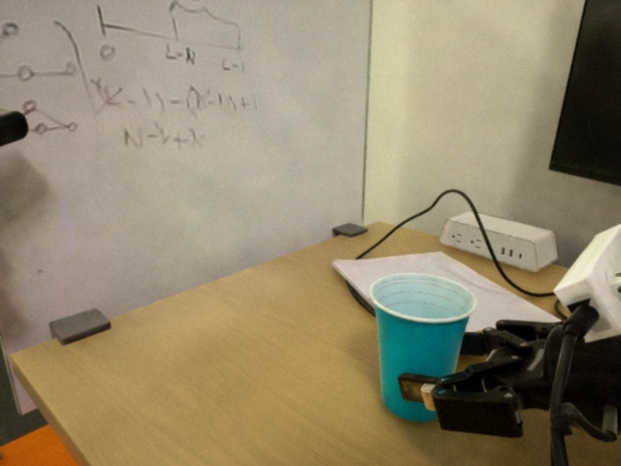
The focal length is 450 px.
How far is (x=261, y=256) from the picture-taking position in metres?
0.838

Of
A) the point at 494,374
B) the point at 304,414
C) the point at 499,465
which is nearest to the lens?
the point at 494,374

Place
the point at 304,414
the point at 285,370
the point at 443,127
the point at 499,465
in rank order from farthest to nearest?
the point at 443,127
the point at 285,370
the point at 304,414
the point at 499,465

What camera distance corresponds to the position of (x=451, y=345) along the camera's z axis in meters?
0.393

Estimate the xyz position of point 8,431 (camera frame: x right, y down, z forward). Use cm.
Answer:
(-97.5, 64.0, 145.9)

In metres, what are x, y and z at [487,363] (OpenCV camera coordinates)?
(0.139, 0.103, 0.356)

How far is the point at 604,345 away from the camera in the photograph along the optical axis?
30.6cm

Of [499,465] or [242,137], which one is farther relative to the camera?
[242,137]

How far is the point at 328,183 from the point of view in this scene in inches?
36.66

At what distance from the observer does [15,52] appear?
0.496 m

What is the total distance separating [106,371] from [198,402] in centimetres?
12.5

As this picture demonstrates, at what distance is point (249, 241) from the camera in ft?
2.652

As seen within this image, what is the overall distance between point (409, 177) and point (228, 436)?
0.763 meters

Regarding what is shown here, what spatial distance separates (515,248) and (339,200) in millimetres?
365

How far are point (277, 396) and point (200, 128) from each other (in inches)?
16.40

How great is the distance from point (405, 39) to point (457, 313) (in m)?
0.726

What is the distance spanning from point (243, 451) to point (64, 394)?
208mm

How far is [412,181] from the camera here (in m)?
1.033

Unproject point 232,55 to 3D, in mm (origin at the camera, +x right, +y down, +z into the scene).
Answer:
(-120, -273, 697)

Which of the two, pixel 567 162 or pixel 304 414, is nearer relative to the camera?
pixel 304 414

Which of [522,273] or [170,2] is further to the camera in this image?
[522,273]

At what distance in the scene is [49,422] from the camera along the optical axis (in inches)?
17.88

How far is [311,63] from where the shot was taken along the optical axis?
82.3cm
